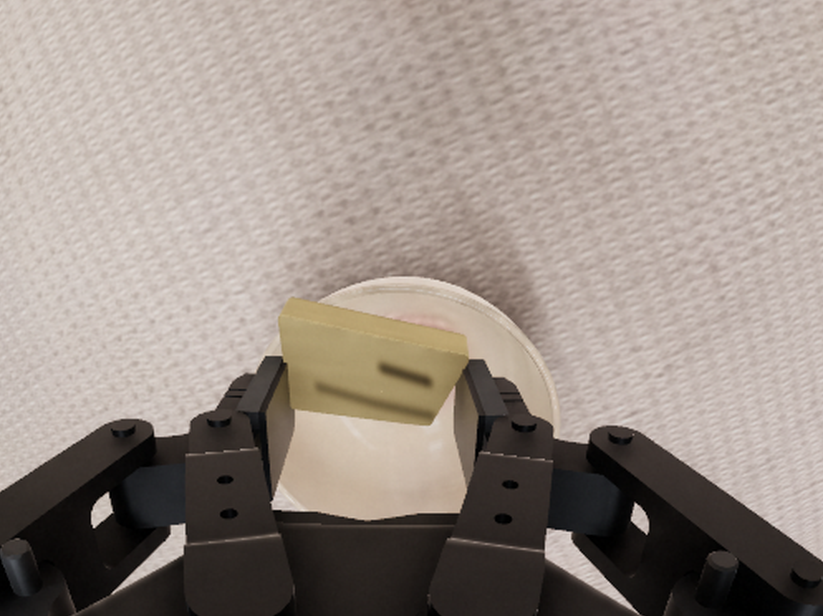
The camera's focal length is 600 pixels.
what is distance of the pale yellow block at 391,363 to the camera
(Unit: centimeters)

About 15 centimeters.

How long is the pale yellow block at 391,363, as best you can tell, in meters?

About 0.04 meters.

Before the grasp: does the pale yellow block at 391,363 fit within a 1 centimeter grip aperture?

No.

